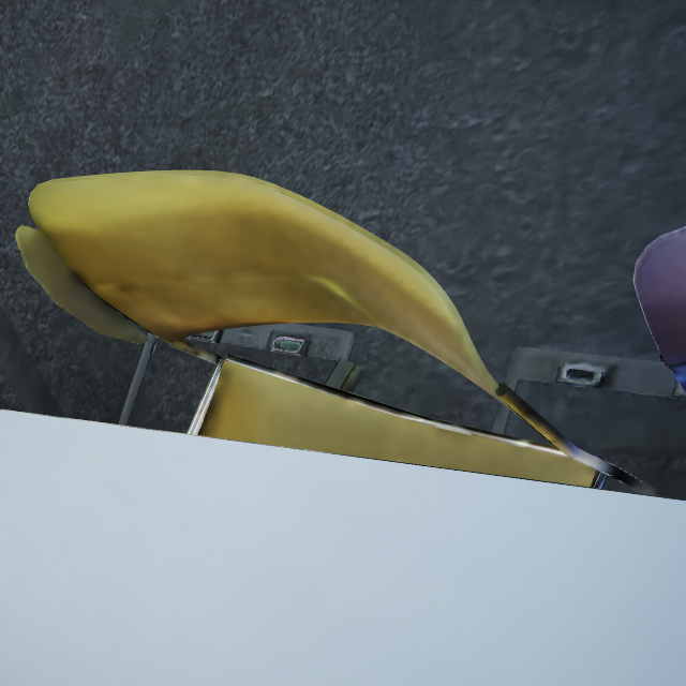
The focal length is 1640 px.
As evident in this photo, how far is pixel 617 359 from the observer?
6.400 ft

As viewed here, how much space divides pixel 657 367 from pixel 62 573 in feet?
2.859

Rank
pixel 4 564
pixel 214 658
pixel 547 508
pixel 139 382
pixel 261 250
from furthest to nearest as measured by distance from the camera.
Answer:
pixel 139 382, pixel 261 250, pixel 4 564, pixel 214 658, pixel 547 508

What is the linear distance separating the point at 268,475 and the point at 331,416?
0.418 m

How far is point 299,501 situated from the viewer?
1207 millimetres

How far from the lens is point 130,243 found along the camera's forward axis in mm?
1479

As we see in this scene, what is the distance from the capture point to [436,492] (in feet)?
3.773

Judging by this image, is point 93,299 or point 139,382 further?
point 139,382

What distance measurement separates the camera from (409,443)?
5.249 feet

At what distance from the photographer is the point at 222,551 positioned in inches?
48.26

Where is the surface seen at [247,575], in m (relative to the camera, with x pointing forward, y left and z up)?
(1.207, 0.070, -0.170)

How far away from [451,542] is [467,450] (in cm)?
42.3

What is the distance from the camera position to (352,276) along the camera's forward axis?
137.3cm

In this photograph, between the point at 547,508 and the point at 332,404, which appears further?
the point at 332,404

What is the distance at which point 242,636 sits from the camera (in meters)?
1.189

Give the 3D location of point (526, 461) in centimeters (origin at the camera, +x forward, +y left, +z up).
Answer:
(149.8, -16.8, -10.8)

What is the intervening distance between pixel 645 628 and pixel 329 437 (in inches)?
25.23
